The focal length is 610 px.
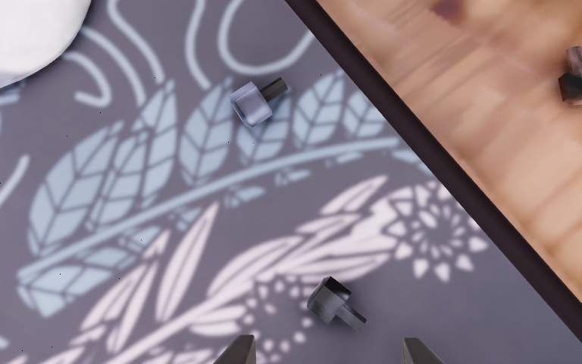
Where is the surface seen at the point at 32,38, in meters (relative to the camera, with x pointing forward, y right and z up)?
(0.156, -0.067, 0.037)

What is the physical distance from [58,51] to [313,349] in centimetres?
10.5

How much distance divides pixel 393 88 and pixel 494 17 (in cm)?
3.5

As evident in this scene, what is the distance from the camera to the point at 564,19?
168 mm

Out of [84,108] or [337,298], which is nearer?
[337,298]

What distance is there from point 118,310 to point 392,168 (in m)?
0.08

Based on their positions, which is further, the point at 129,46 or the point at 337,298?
the point at 129,46

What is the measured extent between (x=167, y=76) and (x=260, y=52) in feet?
0.09

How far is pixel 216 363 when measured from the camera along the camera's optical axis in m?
0.10

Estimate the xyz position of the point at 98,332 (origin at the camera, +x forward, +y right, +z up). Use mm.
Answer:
(157, -50, -39)

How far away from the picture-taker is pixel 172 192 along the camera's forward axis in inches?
6.37

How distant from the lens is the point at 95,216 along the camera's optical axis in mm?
162

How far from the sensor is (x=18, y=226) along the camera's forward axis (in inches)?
6.38

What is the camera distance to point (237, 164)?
0.16 metres

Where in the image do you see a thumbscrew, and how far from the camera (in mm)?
[336,294], 146 mm

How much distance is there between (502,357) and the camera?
0.15 m

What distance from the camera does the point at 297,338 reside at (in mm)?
155
